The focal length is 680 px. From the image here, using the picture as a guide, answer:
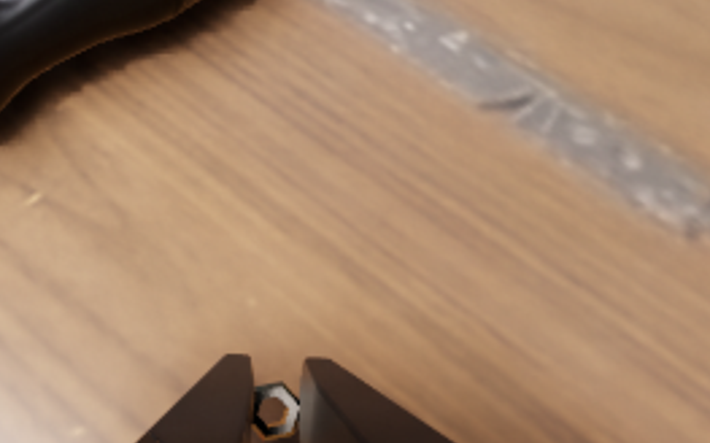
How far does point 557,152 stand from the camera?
0.551 ft

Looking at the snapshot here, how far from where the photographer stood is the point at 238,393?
0.08 meters

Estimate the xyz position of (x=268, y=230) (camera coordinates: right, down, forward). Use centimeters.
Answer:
(-2.0, 0.3, 14.3)

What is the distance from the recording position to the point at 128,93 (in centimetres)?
15.5

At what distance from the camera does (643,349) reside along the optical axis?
0.14 metres

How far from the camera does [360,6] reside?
182 mm

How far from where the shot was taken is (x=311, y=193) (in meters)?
0.15

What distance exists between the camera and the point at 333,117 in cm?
16.2

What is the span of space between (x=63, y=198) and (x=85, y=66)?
37mm

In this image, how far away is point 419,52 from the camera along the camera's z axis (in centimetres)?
17.7

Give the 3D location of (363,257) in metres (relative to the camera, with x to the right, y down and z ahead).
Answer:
(0.000, 0.008, 0.144)

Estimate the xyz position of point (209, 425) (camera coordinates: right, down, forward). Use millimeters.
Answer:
(-17, 23, 72)

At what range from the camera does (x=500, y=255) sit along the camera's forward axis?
0.15 meters
